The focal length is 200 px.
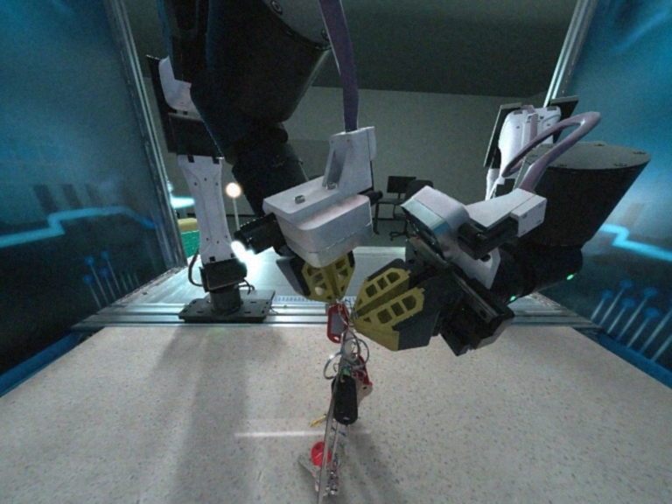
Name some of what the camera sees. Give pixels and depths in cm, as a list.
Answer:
- metal key plate [349, 379]: 16.6 cm

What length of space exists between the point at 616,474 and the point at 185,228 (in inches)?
77.18

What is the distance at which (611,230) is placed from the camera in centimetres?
48.6

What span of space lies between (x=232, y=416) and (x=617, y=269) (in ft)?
2.84

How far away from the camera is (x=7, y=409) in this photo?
11.30 inches

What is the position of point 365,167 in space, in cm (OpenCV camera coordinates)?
(1.6, -4.5, 10.5)

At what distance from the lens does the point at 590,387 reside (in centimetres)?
34.7

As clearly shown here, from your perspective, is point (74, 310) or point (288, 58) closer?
point (288, 58)

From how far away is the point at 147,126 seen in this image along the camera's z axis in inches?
22.85

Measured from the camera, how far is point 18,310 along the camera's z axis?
365 mm

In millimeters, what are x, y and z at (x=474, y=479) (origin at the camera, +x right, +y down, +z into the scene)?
(164, 269, 234)

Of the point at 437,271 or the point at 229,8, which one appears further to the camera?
the point at 437,271

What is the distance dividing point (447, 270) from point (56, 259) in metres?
0.72

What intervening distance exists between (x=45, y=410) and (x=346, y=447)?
17.15 inches

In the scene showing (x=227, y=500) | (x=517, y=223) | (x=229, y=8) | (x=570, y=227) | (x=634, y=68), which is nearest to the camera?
(x=229, y=8)

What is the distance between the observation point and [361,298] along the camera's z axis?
17.9cm

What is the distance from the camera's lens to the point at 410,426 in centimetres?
28.3

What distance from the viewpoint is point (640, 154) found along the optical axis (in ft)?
0.40
